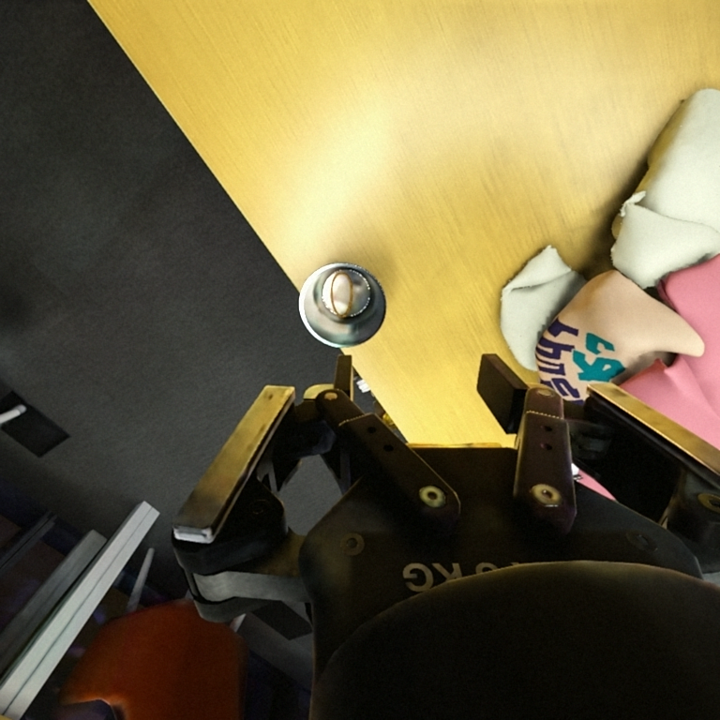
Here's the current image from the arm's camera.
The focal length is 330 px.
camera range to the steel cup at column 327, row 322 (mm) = 338
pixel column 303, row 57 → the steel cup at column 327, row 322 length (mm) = 218
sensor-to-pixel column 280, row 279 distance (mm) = 1075
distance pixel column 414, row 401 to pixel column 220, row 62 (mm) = 372
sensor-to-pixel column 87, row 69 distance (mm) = 849
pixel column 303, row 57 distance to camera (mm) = 262
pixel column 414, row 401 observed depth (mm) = 402
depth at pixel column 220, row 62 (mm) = 265
